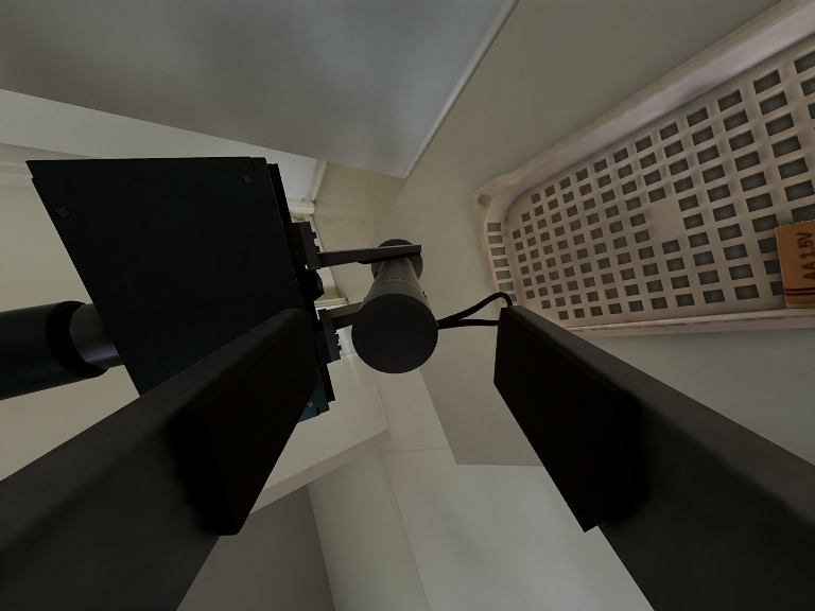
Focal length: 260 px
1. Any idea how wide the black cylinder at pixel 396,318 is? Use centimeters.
Approx. 2.7 cm.
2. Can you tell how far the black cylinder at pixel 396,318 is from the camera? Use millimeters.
Approx. 78 mm.
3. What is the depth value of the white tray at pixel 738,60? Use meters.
Approx. 0.155 m.
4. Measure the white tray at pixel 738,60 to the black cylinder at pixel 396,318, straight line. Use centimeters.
Approx. 26.6 cm.
